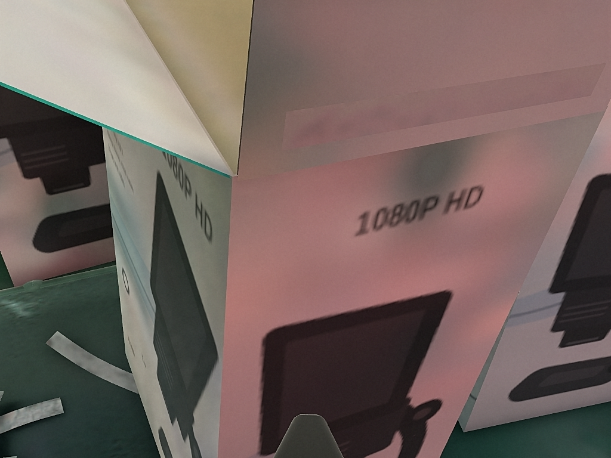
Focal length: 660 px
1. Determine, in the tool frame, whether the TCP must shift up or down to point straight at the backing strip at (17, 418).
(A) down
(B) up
(A) down
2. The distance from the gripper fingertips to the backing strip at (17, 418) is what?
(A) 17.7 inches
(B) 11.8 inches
(B) 11.8 inches
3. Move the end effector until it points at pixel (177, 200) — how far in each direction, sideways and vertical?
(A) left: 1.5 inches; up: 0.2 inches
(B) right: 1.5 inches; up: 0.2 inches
(A) left: 1.5 inches; up: 0.2 inches
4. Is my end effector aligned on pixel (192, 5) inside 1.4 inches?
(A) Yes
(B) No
(B) No
